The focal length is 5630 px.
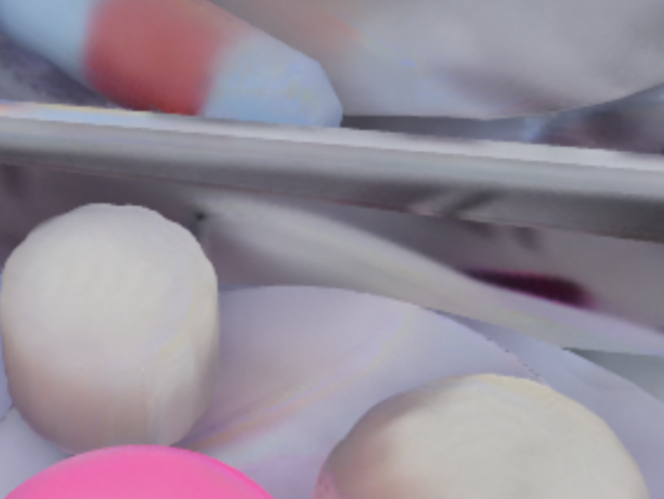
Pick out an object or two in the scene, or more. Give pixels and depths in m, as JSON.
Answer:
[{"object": "cream pillar candle", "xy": [100, 299], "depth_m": 1.048}]

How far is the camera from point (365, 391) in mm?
1076

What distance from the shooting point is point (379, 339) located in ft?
3.555

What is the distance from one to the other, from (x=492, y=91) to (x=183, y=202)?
3.13 inches

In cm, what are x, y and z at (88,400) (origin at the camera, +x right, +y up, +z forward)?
(-4.5, -2.8, 105.0)

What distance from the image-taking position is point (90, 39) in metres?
1.114

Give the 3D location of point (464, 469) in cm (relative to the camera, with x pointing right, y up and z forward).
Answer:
(2.4, -4.0, 103.6)

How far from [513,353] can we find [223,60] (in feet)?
0.267

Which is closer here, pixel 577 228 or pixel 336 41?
pixel 577 228

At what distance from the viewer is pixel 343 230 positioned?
109.0cm

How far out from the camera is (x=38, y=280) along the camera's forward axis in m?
1.052

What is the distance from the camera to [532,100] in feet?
3.727

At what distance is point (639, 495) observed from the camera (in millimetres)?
1044

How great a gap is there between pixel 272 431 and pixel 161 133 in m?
0.060

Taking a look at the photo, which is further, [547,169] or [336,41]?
[336,41]

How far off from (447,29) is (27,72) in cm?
8.9

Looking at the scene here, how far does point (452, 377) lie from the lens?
105.8cm
